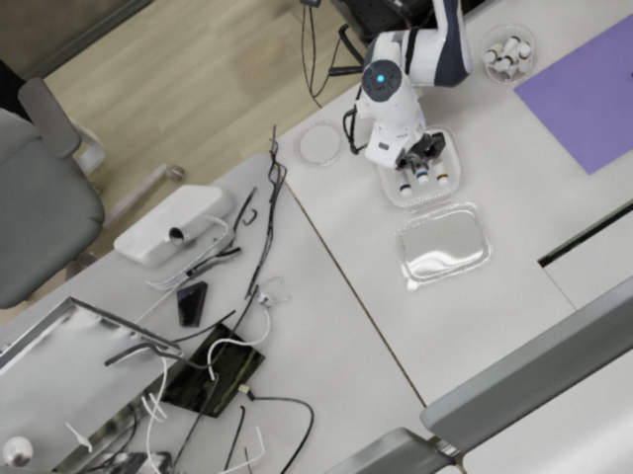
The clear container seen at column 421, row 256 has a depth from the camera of 1.41 m.
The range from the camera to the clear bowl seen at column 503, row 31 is 1.50 m.
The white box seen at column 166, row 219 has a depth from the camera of 1.57 m.
